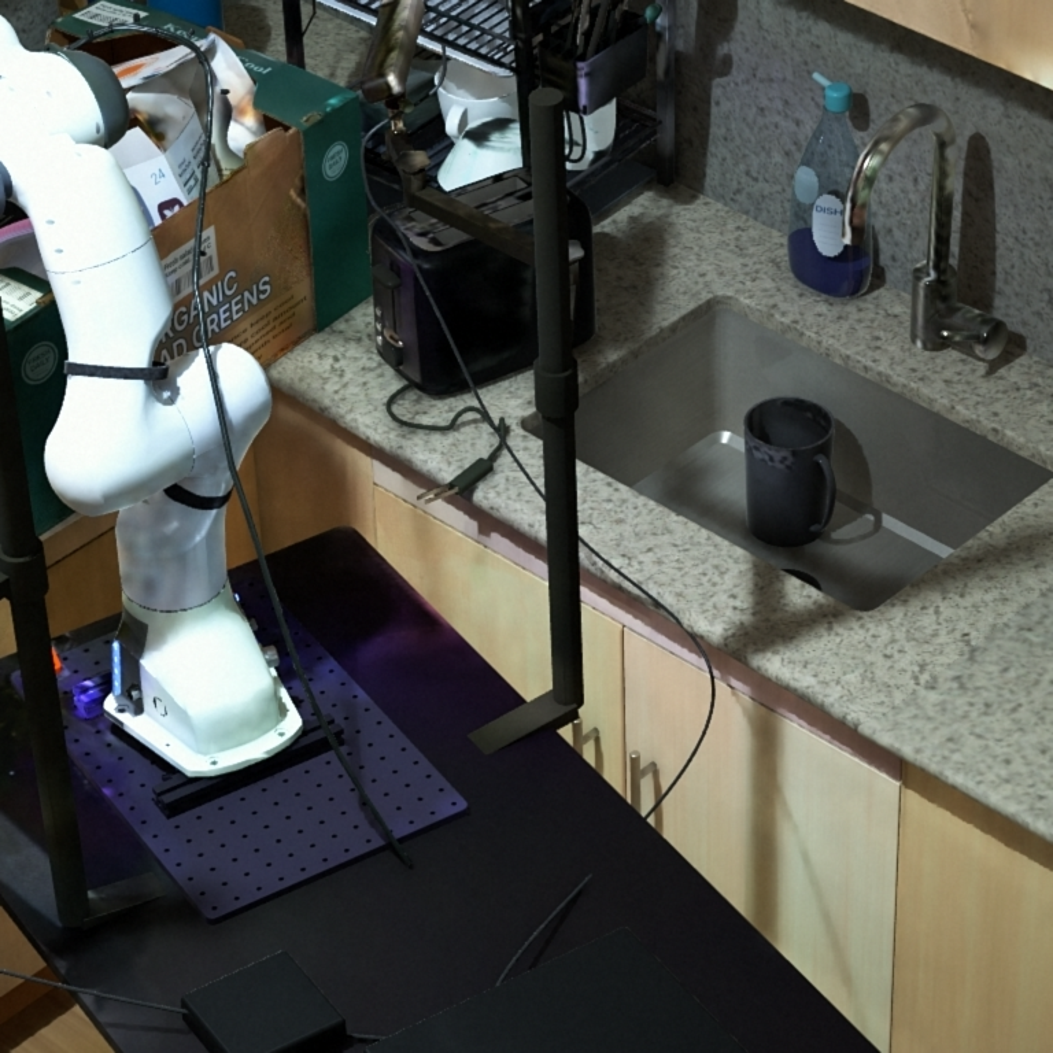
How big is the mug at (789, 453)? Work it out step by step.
Physical size ≈ 18.1 cm
Opposite edges: (788, 396), (791, 546)
Size in the image = √((791 - 788)² + (546 - 396)²) = 150 px
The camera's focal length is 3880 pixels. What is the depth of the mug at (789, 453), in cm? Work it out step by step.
Depth = focal length × physical size / size in the image = 3880 × 18.1 / 150 = 468.2 cm
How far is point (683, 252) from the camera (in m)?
4.778
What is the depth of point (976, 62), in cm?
442.7
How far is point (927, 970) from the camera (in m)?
4.280
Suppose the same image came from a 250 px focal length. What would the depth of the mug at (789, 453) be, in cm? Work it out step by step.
Depth = focal length × physical size / size in the image = 250 × 18.1 / 150 = 30.2 cm
